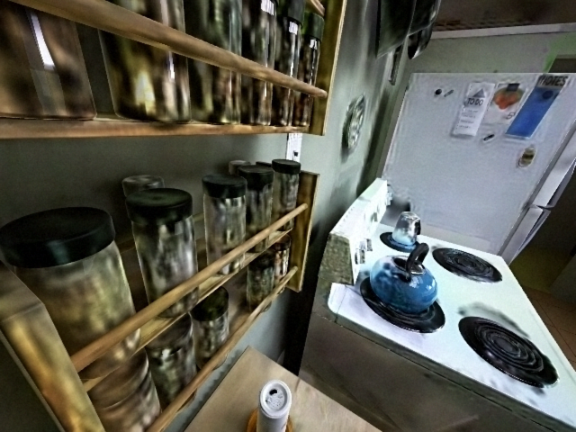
Between the hanging utensil seen at <389, 40> and the spice rack jar seen at <168, 262>, which is further from where the shot was taken? Tell me briefly.
the hanging utensil

Which would the camera see as farther away: the blue kettle seen at <403, 283> or point <51, 324>? Tell me briefly.
That would be the blue kettle seen at <403, 283>.

Estimate the depth separation of point <321, 347> relative to point <112, 141>. Tell me briefly.
I'd say 0.515 m.

Which of point <410, 238> and point <24, 295> is at the greater distance from the camera? Tell me briefly.
Farther: point <410, 238>

Camera distance of point <263, 389>? Tell me briefly.
Approximately 0.336 m.

